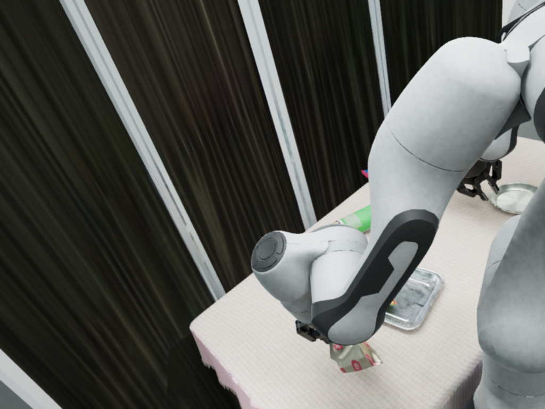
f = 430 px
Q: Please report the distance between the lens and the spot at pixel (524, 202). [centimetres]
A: 121.6 cm
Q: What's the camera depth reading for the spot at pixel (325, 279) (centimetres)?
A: 60.8 cm
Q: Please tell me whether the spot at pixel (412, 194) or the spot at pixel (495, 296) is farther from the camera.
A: the spot at pixel (495, 296)
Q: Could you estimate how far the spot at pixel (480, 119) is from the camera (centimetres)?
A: 40.9 cm
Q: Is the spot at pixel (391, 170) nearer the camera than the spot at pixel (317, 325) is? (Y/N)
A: Y
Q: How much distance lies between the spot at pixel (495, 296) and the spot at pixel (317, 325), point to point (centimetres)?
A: 23.3 cm
